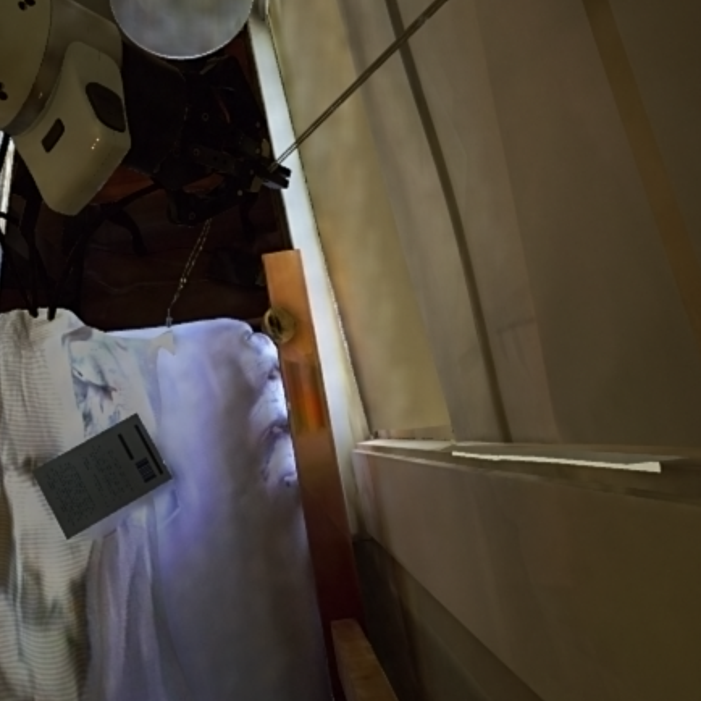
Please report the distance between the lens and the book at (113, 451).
1027 millimeters
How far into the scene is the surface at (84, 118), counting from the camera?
317 millimeters
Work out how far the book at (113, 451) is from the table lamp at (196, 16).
769 millimeters
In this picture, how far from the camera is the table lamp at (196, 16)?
1067 millimeters
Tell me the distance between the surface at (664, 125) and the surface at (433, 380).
464 millimeters
